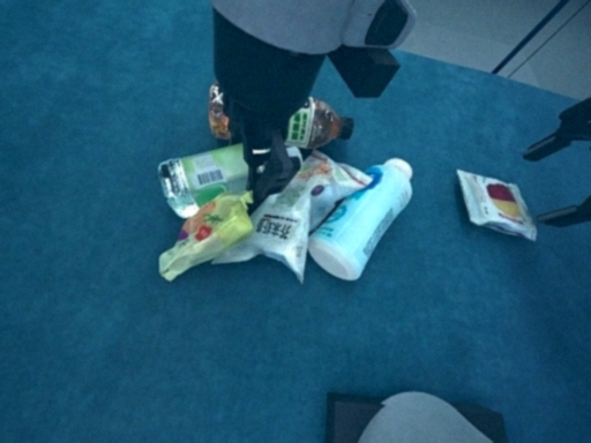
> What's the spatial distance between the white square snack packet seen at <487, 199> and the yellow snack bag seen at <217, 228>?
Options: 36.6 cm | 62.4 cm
36.6 cm
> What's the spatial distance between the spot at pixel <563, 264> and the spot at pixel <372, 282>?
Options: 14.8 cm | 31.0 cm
31.0 cm
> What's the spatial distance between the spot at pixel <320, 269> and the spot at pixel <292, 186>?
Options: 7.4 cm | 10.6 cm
10.6 cm
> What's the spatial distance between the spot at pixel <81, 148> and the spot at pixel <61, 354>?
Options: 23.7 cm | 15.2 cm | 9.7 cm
23.7 cm
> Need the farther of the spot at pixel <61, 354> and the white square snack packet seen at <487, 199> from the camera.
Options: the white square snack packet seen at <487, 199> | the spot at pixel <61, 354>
the white square snack packet seen at <487, 199>
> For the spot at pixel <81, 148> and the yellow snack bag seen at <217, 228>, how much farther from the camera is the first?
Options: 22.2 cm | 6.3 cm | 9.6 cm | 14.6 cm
9.6 cm
